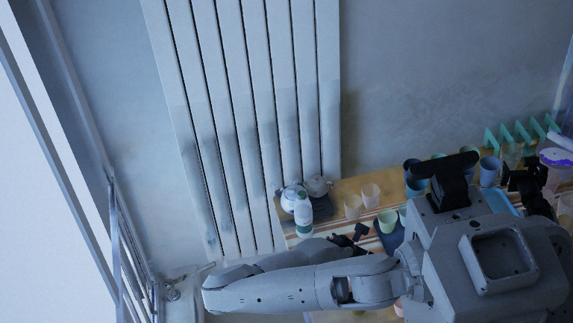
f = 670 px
What's the range from the camera to the spot at pixel (247, 283) (feet)? Roughly is fine. Say it as you would aloud.
Answer:
Six feet.
If you stretched a string from the water bottle at pixel (304, 214) straight to the spot at pixel (469, 273), how long would it be (feet)? Roughly is fine. Say it as you would aloud.
Answer:
Three feet.
Guess how far the water bottle at pixel (304, 214) is from the lens. I need it in feet. Roughly is fine. Say it as you would aloud.
Answer:
Eight feet.
What's the distance from my viewpoint to the blue tumbler at pixel (492, 168) (feet)? Roughly is fine. Say it as you would aloud.
Answer:
Eight feet.
How far is the spot at pixel (189, 141) from me, looking through this camera (feet)? Roughly is fine. Say it as you would aloud.
Answer:
Eight feet.
Depth of the spot at pixel (329, 155) from the viewer (feet)? Roughly is fine. Say it as you would aloud.
Answer:
Eight feet.
At what distance from the camera does the spot at pixel (318, 247) appear (feet)? Roughly is fine. Say it as you would aloud.
Answer:
Seven feet.
which one closer to camera, the spot at pixel (253, 249) or the spot at pixel (469, 273)?
Answer:
The spot at pixel (469, 273).
